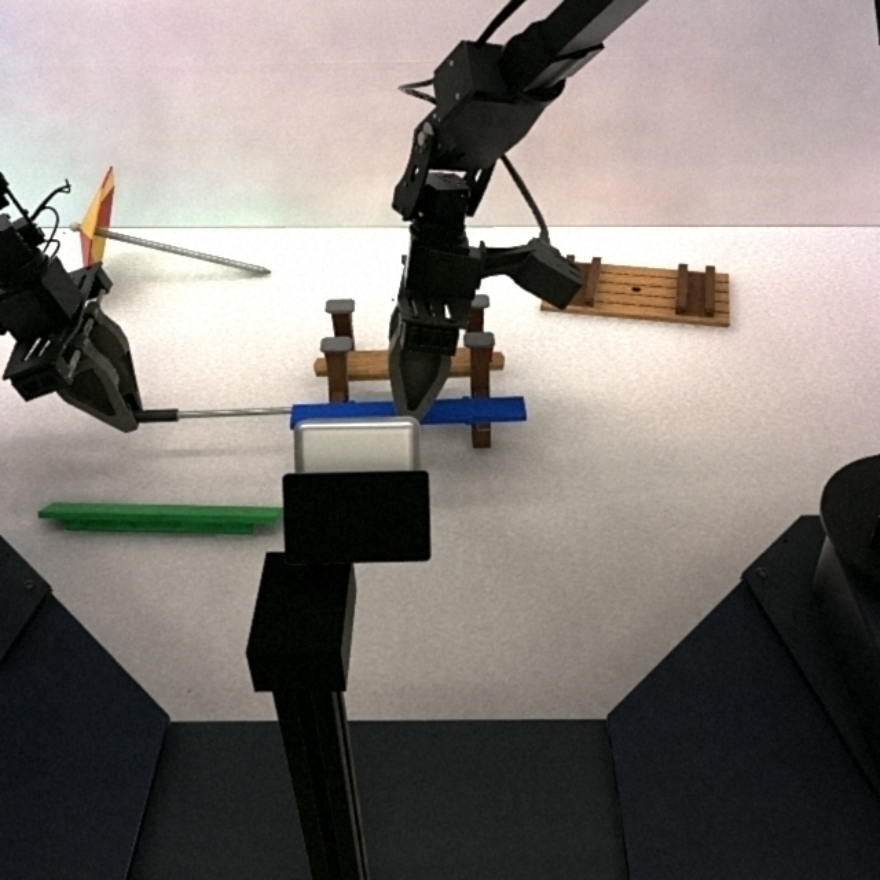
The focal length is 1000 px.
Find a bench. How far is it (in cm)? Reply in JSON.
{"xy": [183, 514], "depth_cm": 77.7}
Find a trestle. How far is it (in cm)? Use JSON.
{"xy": [344, 318], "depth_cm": 88.4}
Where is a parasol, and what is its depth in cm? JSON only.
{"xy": [95, 252], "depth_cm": 109.9}
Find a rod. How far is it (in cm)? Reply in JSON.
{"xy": [165, 415], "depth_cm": 83.0}
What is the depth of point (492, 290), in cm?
106.6
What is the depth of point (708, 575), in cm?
73.8
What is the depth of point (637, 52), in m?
1.046
